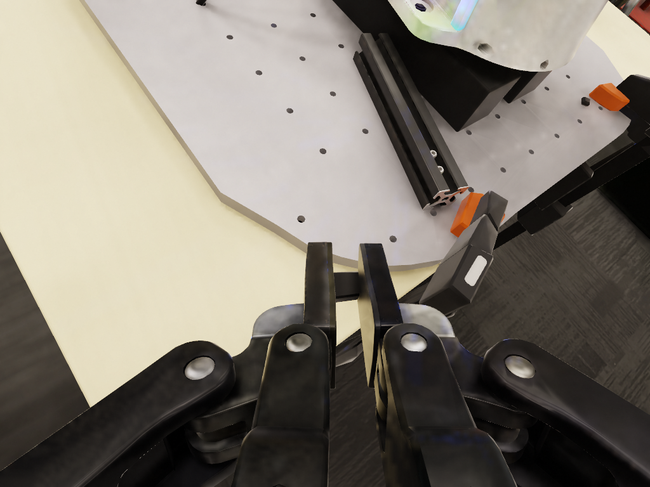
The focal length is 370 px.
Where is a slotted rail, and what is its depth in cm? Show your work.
Location: (401, 99)
Endpoints: (385, 129), (427, 109)
Size in pixels = sqrt((427 - 385)^2 + (129 - 109)^2) = 47 px
Physical size: about 3.4 cm
Distance from the camera = focal length * physical size / size in pixels = 370 * 3.4 / 47 = 26.8 cm
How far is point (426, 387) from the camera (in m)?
0.063
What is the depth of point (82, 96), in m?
0.253
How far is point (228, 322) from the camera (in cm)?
21.1
